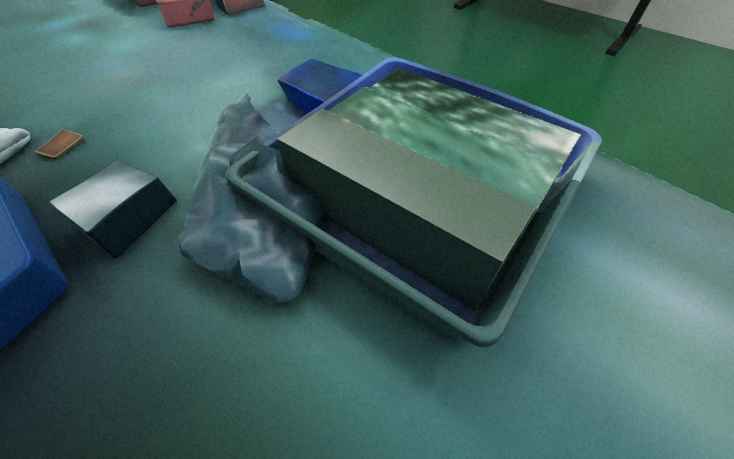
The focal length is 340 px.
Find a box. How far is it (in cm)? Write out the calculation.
Location: (138, 200)
Endpoints: (82, 232), (143, 171)
Apparent size = √((143 − 82)² + (232 − 171)²) = 86 px
True size ≈ 12.9 cm
Distance = focal length × true size ÷ apparent size = 340 × 12.9 ÷ 86 = 51.0 cm
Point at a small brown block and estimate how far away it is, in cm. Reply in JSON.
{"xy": [64, 140], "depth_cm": 64.7}
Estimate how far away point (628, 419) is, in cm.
37.1
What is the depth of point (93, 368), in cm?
39.8
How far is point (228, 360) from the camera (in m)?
0.406
